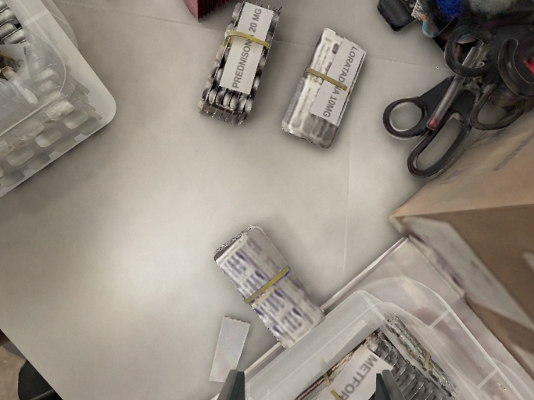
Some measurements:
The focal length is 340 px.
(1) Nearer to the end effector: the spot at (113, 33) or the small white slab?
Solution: small white slab
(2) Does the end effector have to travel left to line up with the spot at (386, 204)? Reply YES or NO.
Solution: NO
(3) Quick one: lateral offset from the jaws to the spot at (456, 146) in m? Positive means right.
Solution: 0.129
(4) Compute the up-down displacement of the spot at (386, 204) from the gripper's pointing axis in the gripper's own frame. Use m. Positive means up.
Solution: 0.069
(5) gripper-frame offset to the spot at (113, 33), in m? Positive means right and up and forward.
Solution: (-0.165, 0.217, 0.170)
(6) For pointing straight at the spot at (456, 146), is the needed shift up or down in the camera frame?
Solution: up
